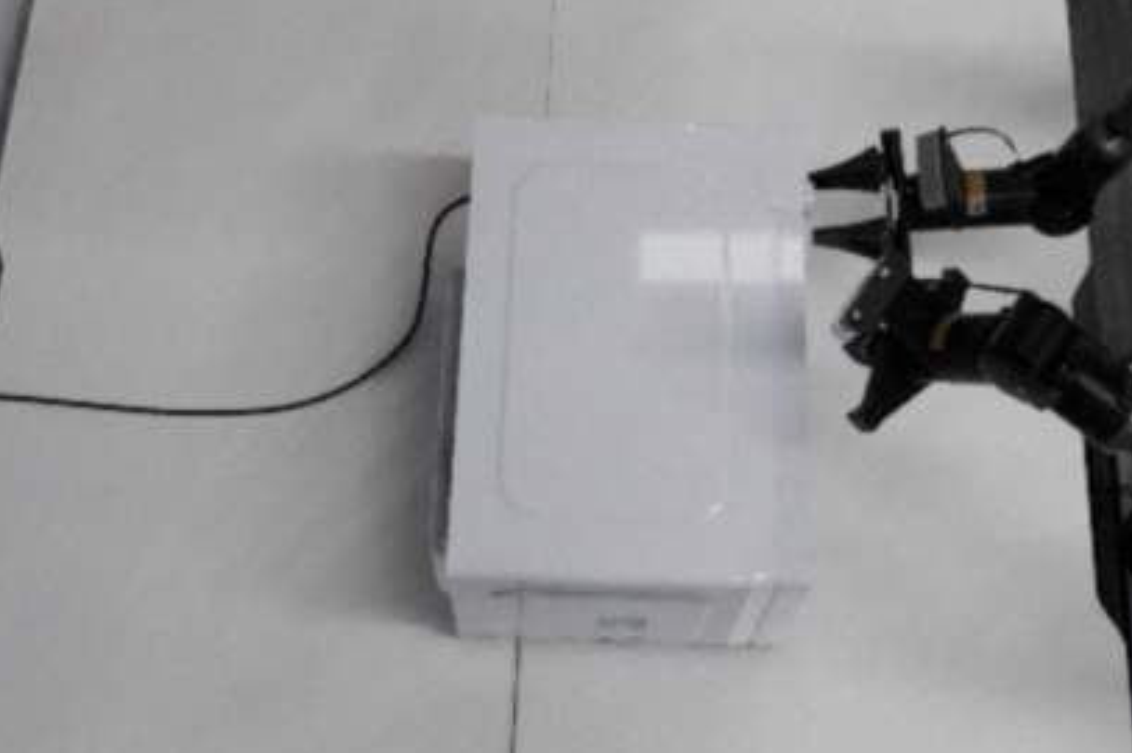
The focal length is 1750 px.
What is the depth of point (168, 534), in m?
1.748
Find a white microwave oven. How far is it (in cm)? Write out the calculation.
Pixel: (581, 497)
Opposite edges: (618, 641), (630, 120)
Span in the image = sqrt((630 - 618)^2 + (641 - 120)^2) = 521 px
Actual span: about 48.6 cm
Distance from the camera = focal length * actual span / span in the image = 1750 * 48.6 / 521 = 163.2 cm
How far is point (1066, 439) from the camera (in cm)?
180.9
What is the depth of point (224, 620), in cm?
171.3
